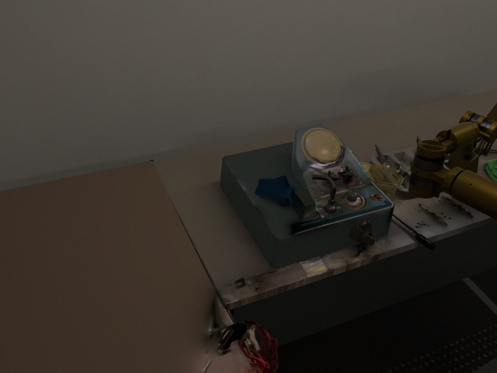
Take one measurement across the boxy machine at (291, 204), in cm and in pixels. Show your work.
True span ≈ 44.9 cm
Edge pixels: (248, 232), (359, 162)
Apparent span = sqrt((359 - 248)^2 + (232 - 162)^2) = 131 px
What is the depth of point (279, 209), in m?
1.611
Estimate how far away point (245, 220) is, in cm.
170.2
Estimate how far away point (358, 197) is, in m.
1.671
